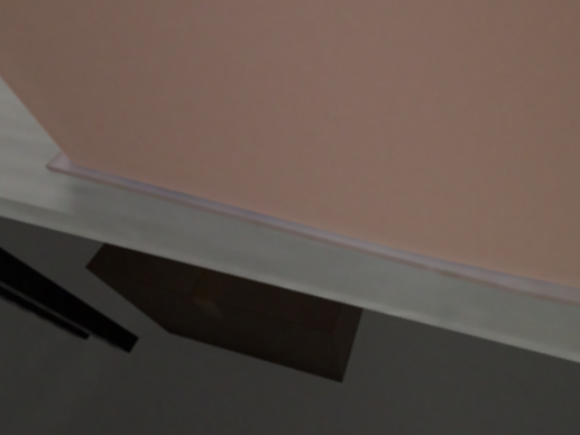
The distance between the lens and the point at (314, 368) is 78 cm.
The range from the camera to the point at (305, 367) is 80 cm.
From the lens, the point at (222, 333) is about 79 cm away.
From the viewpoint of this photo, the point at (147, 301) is 77 cm away.
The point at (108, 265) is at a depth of 71 cm.
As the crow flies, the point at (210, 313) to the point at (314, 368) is 27 cm.
